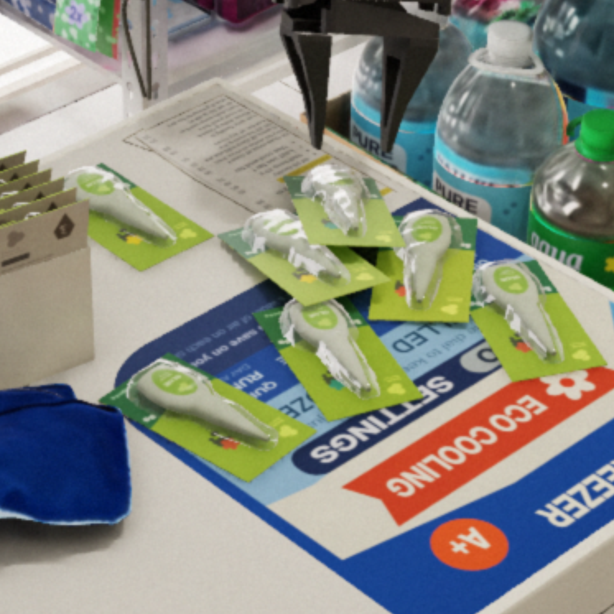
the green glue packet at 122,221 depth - 1.56 m.
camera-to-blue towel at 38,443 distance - 1.33 m.
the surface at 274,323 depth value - 1.49 m.
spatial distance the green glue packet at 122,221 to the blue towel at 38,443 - 0.27 m.
